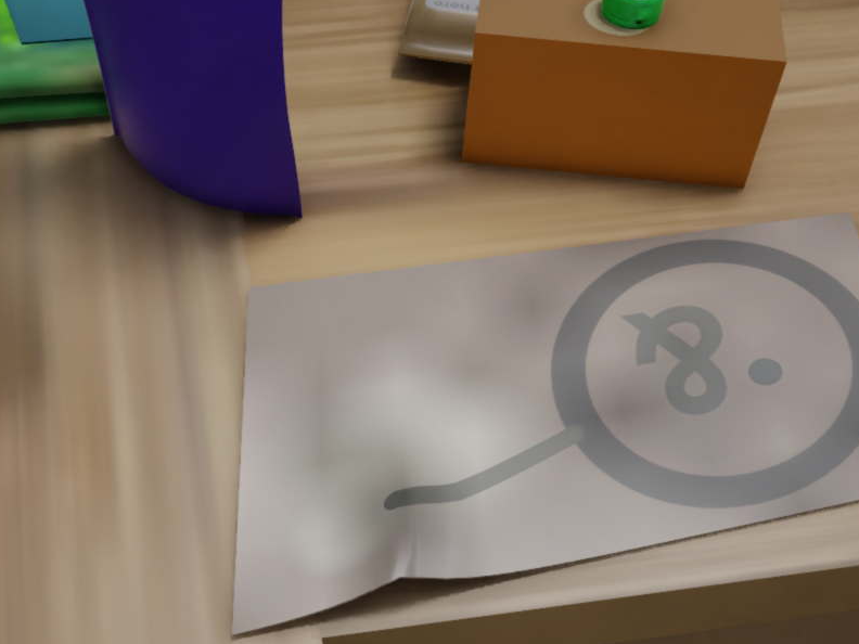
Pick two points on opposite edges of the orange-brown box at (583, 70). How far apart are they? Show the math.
Physical size ≈ 14.7 cm
Edges: (471, 60), (777, 88)
Size in pixels = √((777 − 471)² + (88 − 60)²) = 307 px
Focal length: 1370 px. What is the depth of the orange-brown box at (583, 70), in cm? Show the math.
Distance from the camera = focal length × physical size ÷ size in pixels = 1370 × 14.7 ÷ 307 = 65.6 cm
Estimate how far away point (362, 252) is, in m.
0.67
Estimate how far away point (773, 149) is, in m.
0.72
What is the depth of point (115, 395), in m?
0.61
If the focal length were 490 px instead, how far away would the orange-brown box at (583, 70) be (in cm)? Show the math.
Distance from the camera = focal length × physical size ÷ size in pixels = 490 × 14.7 ÷ 307 = 23.5 cm
